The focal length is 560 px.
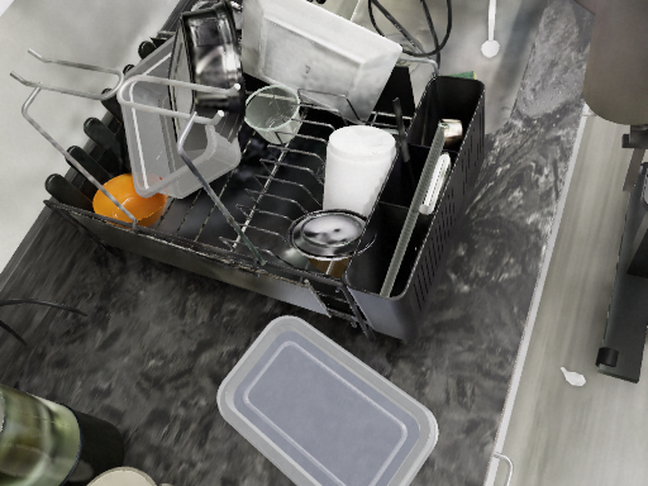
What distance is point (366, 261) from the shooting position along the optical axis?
548 mm

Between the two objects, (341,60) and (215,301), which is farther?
(215,301)

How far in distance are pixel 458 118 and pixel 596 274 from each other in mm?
1053

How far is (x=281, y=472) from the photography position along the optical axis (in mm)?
602

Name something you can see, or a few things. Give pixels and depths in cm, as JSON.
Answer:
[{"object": "long grey rod", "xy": [420, 190], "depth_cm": 50.3}, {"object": "translucent plastic lid", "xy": [314, 442], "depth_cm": 60.7}]

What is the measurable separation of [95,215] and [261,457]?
327 mm

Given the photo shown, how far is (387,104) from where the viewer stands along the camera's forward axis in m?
0.692

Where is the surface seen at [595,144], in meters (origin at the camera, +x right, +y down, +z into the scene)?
(0.815, -0.295, 1.673)

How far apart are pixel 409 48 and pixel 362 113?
0.423 m

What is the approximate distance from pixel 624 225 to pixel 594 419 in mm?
520

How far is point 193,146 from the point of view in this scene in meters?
0.710

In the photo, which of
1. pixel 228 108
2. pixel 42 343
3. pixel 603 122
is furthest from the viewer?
pixel 603 122

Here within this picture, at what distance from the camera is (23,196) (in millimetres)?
712

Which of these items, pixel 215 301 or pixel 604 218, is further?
pixel 604 218

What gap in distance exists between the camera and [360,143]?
58.2 cm

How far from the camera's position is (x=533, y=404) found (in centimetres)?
138.2

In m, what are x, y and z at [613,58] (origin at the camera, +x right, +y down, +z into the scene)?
(0.082, -0.052, 0.158)

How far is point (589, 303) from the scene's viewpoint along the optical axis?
146.1cm
